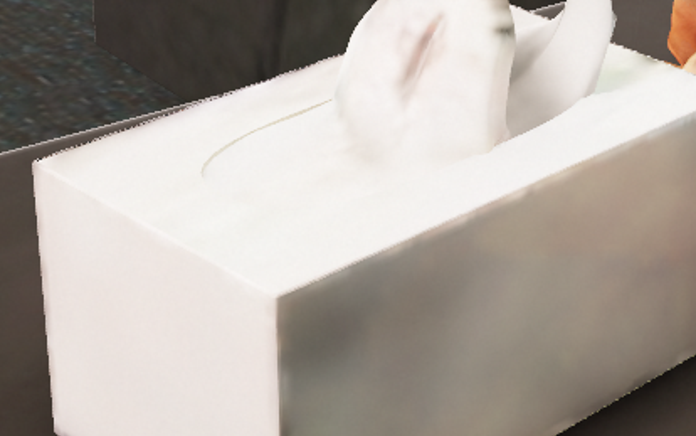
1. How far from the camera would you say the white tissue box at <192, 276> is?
0.580 m
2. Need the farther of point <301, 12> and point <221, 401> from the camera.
Point <301, 12>
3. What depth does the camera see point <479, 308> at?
0.615 m
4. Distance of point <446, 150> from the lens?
0.630 m
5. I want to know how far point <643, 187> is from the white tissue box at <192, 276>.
0.158 m
